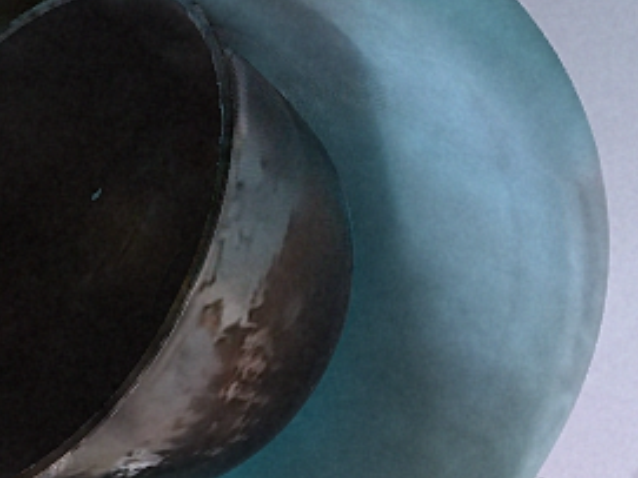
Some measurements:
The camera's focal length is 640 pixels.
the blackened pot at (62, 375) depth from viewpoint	45 centimeters.
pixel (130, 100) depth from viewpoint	43 centimeters.
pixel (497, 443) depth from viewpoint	31 centimeters.
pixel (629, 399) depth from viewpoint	94 centimeters.
